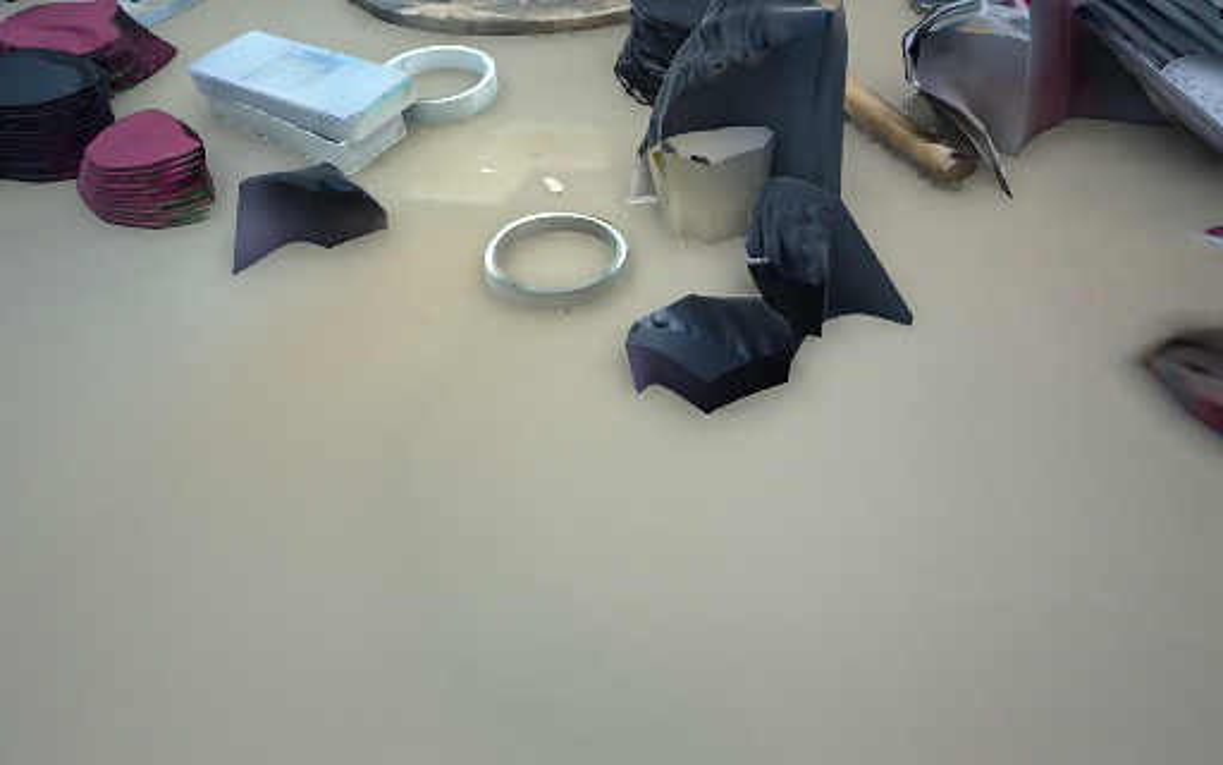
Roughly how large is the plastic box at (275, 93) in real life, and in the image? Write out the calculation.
True size: about 17.1 cm
Edges: (186, 67), (405, 131)
Apparent size = sqrt((405 - 186)^2 + (131 - 67)^2) = 228 px
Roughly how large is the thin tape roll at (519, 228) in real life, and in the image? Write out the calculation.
True size: about 8.6 cm
Edges: (485, 260), (625, 260)
Apparent size = 625 - 485 = 140 px
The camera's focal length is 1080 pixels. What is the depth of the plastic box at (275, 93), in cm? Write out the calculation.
Depth = focal length * true size / apparent size = 1080 * 17.1 / 228 = 81.0 cm
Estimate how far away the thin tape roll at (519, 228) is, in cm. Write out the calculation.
Depth = focal length * true size / apparent size = 1080 * 8.6 / 140 = 66.3 cm
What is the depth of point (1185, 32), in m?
0.672
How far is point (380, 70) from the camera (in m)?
0.770
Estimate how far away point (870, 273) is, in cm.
62.7
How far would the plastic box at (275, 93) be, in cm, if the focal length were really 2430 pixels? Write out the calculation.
Depth = focal length * true size / apparent size = 2430 * 17.1 / 228 = 182.2 cm
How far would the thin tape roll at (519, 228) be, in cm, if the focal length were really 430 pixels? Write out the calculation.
Depth = focal length * true size / apparent size = 430 * 8.6 / 140 = 26.4 cm
